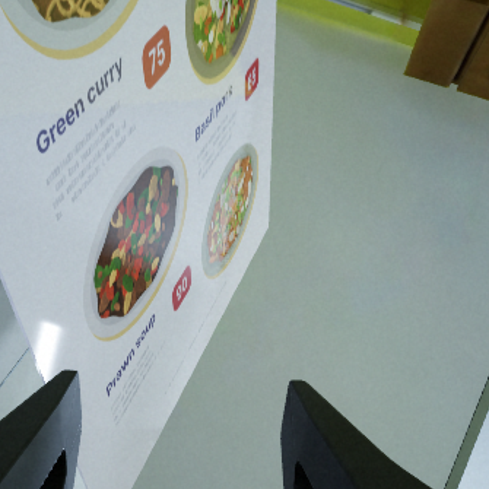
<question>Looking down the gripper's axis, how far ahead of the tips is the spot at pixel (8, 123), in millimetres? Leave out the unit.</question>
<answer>44</answer>
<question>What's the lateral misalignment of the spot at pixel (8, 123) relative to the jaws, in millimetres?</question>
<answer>39 left</answer>
